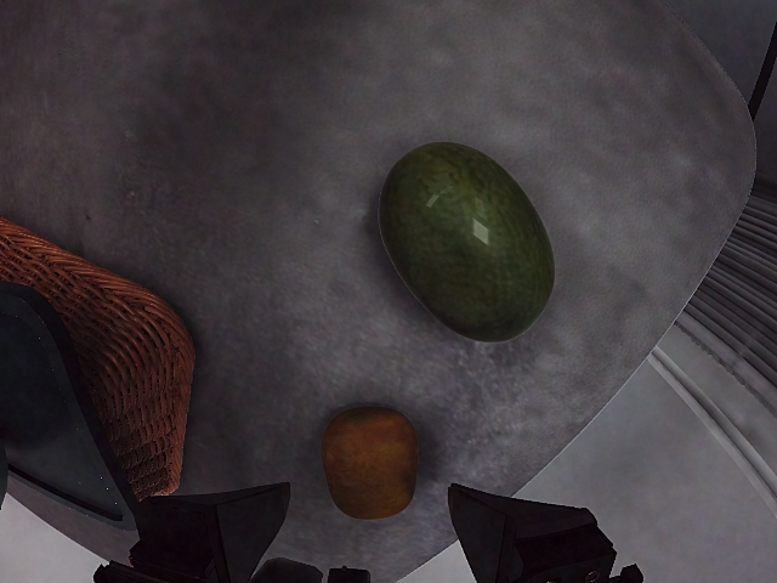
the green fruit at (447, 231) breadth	5.5 centimeters
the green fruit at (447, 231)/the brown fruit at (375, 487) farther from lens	the brown fruit
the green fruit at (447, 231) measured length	7.8 centimeters
